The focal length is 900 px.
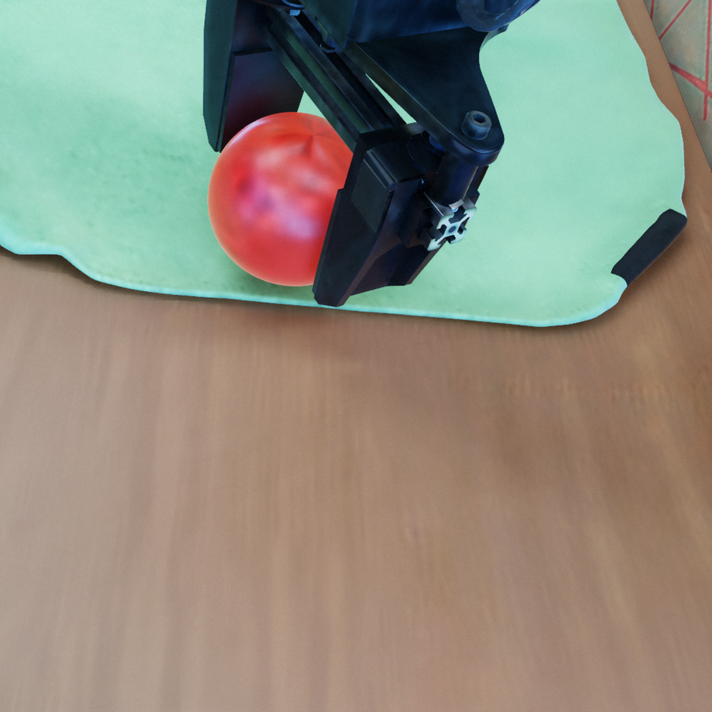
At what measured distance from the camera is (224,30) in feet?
0.728

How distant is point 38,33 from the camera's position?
291mm

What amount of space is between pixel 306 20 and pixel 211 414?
0.098 metres

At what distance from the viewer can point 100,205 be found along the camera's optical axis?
25.3 centimetres

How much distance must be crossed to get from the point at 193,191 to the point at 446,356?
0.290ft

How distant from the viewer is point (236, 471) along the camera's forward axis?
21.6cm

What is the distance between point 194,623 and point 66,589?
0.028m

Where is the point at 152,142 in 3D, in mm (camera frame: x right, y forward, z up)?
(-62, 274, 65)

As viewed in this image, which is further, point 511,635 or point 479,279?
point 479,279

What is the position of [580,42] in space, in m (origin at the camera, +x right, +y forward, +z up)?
(0.092, 0.368, 0.128)

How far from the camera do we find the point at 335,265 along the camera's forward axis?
212 mm

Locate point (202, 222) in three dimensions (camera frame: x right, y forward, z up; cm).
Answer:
(-4.4, 25.9, 3.8)

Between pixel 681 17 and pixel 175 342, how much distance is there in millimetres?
278

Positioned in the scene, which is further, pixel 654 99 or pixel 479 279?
pixel 654 99

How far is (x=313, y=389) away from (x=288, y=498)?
3.3 cm

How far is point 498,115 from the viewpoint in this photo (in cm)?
32.4

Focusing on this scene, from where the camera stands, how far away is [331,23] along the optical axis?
7.36 inches

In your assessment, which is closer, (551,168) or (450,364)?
(450,364)

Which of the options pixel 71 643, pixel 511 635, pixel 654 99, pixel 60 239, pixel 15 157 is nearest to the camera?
pixel 71 643

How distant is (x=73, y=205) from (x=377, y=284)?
89mm

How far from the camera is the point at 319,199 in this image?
8.63 inches

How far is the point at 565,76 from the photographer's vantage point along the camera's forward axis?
13.79 inches

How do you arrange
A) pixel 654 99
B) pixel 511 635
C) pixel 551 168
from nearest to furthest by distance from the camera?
pixel 511 635 < pixel 551 168 < pixel 654 99
